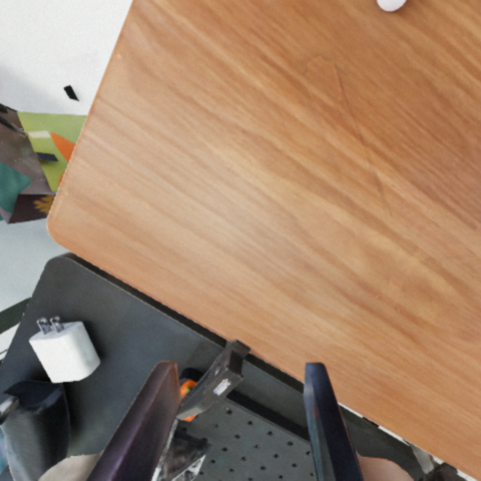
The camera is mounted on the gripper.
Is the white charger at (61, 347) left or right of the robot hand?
I'm going with left.
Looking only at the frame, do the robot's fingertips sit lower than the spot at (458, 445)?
No.
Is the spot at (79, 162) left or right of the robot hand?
I'm going with left.
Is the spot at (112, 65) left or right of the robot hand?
I'm going with left.
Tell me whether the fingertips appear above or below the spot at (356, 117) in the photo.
The fingertips appear below the spot at (356, 117) in the photo.
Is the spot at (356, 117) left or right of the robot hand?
I'm going with right.
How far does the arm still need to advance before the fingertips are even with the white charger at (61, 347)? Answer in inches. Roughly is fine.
It's 3 in.
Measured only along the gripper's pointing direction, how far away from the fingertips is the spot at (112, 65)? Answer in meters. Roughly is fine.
Roughly 0.09 m ahead of the tips.
